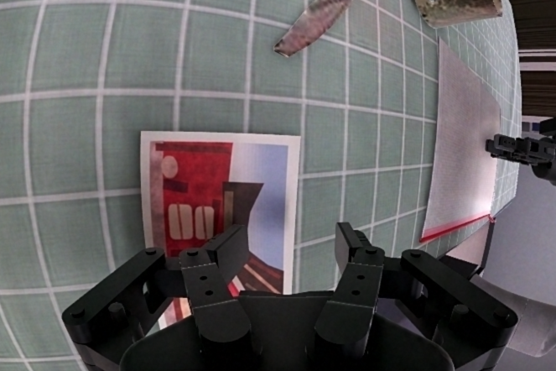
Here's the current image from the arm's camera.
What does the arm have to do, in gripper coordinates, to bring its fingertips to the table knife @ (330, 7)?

Right 1.1 inches; up 5.9 inches; forward 1.7 inches.

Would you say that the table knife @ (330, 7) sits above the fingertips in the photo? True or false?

True.

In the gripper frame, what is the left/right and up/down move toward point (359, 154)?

Right 2.0 inches; up 1.7 inches.

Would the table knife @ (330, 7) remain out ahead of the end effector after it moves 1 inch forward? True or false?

True.

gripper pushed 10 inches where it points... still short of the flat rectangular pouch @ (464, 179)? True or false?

False.

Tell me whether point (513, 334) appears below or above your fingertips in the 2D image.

Below.

